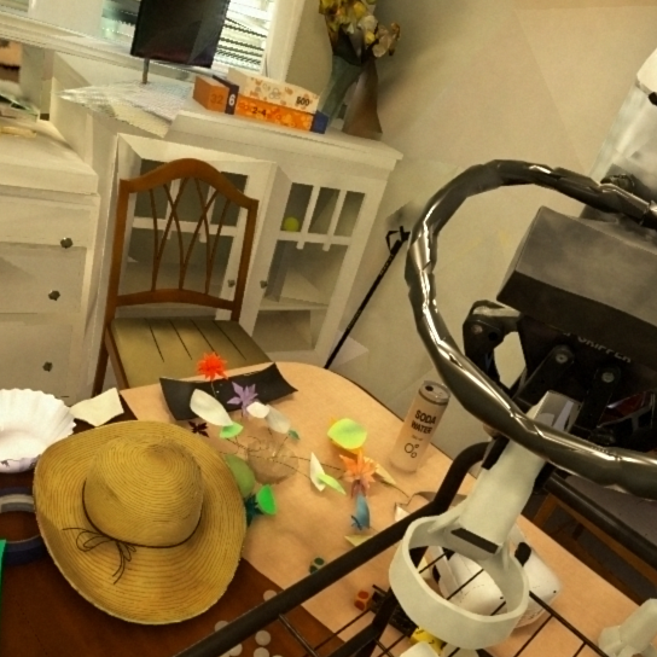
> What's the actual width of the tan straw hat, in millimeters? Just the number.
249
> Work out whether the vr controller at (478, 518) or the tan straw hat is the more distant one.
tan straw hat
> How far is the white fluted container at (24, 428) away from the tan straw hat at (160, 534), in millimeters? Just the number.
341
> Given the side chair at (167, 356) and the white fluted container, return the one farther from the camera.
side chair
